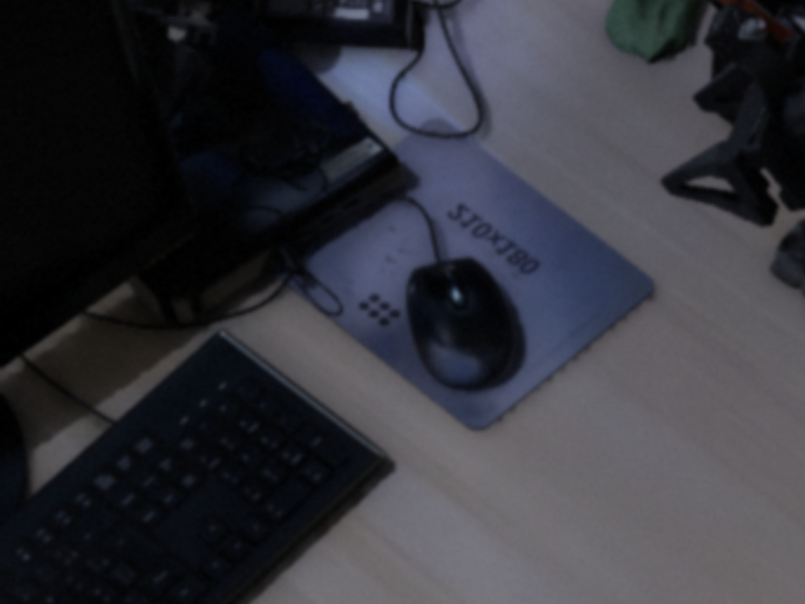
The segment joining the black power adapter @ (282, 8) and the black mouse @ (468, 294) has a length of 0.3 m.
